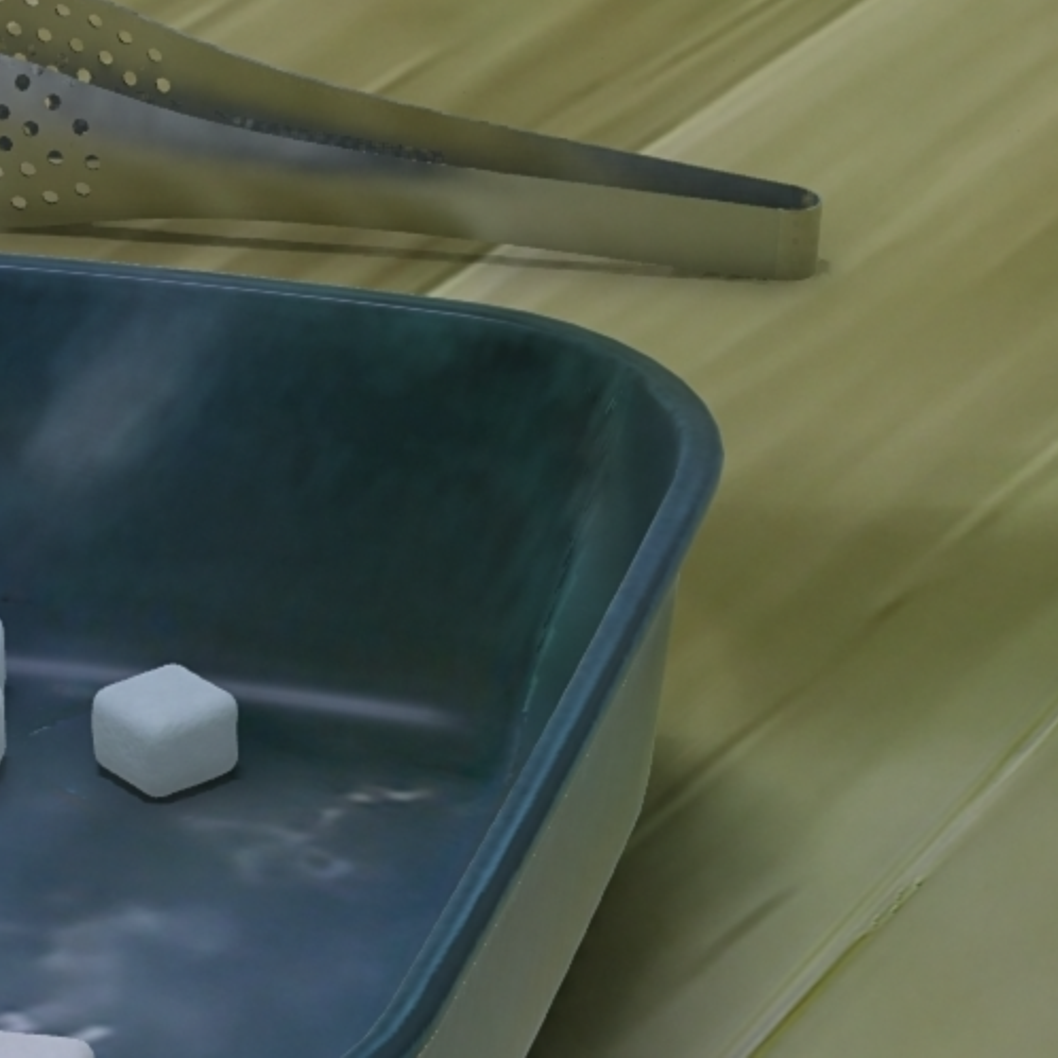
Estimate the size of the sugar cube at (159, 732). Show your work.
True size ≈ 2.2 cm
Edge pixels: (95, 755), (236, 705)
Size in the image = √((236 - 95)² + (755 - 705)²) = 150 px
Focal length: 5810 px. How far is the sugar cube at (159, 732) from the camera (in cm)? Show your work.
Distance = focal length × true size / size in the image = 5810 × 2.2 / 150 = 85.2 cm
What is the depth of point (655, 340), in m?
0.979
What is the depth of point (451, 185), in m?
1.006
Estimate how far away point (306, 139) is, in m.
1.040
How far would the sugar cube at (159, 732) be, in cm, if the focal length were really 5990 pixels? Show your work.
Distance = focal length × true size / size in the image = 5990 × 2.2 / 150 = 87.9 cm
